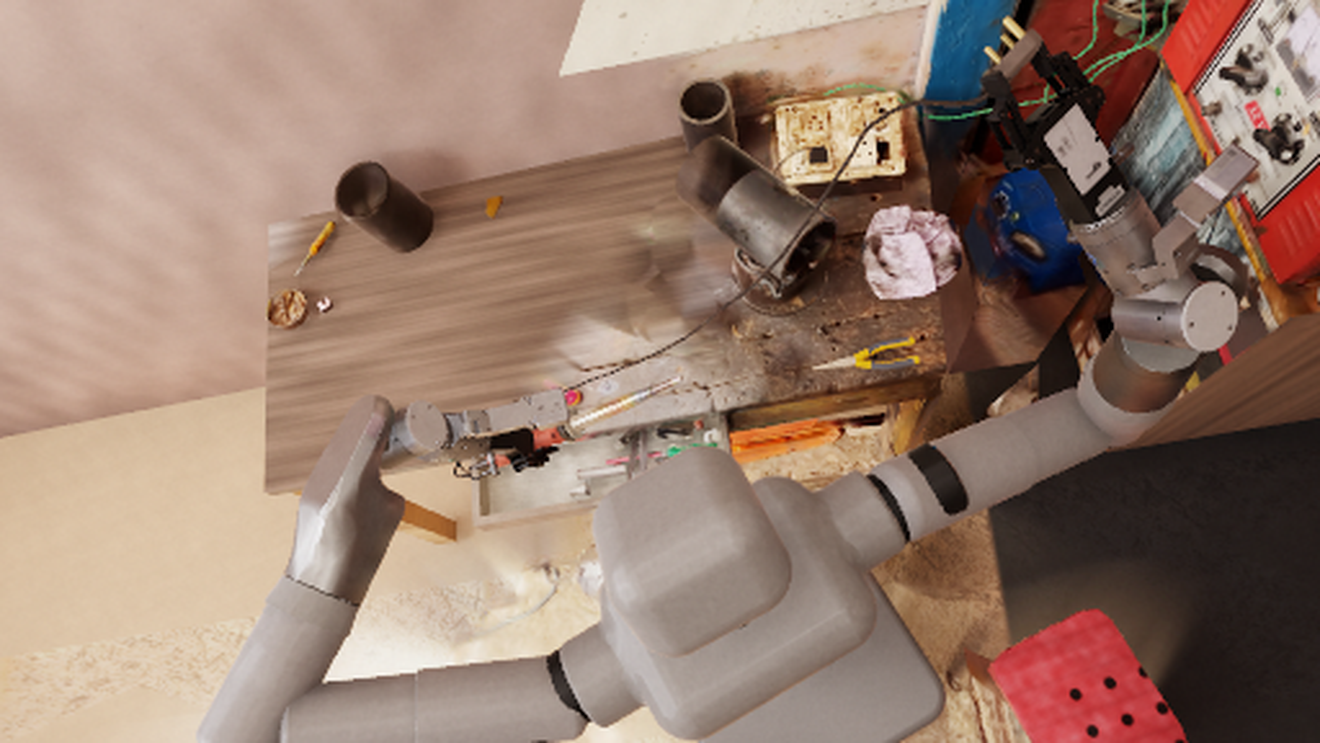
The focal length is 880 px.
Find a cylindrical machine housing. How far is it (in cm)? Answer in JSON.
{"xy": [743, 181], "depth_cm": 125.0}
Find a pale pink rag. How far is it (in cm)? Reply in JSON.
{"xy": [911, 236], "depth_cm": 142.7}
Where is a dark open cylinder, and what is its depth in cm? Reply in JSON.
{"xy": [367, 205], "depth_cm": 157.2}
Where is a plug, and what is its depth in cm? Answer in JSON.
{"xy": [1027, 47], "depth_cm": 65.4}
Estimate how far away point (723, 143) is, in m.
1.298
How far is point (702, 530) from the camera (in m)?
0.696
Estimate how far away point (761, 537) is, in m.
0.701
